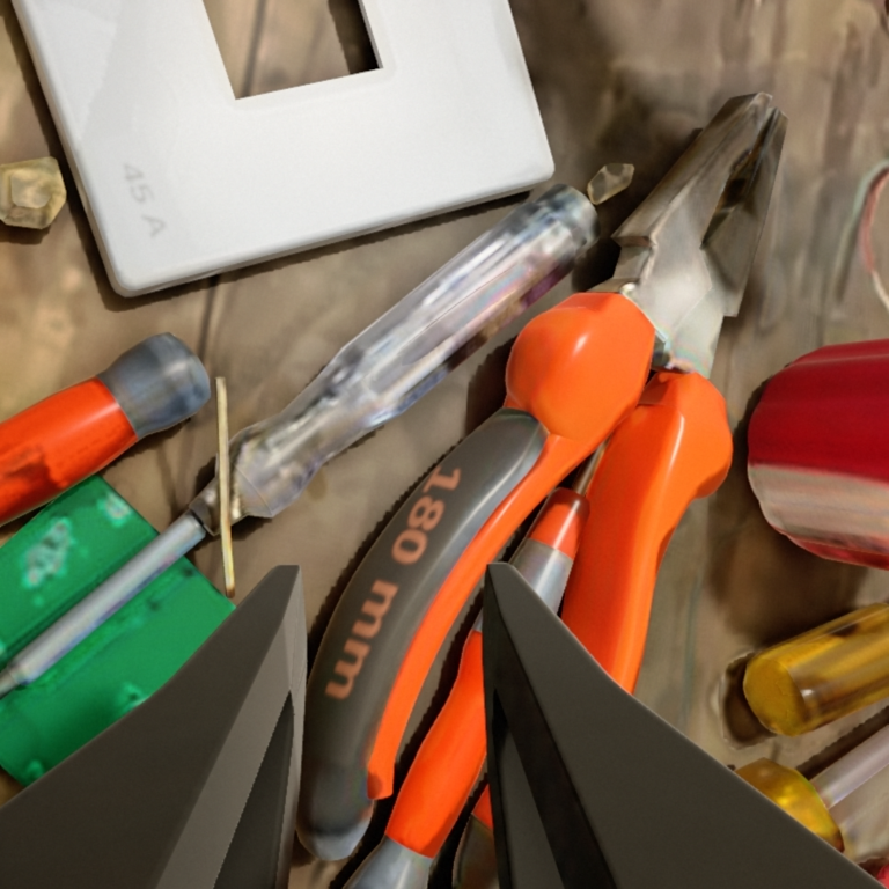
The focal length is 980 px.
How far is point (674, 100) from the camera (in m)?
0.216
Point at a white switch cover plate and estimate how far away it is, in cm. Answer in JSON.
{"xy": [316, 181], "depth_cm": 17.5}
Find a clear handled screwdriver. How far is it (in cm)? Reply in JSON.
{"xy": [401, 364], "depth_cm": 17.3}
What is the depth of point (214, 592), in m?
0.170
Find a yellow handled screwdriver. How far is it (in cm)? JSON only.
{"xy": [795, 690], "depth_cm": 20.7}
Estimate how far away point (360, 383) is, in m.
0.171
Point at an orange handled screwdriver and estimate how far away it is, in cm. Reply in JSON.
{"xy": [94, 404], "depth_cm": 15.5}
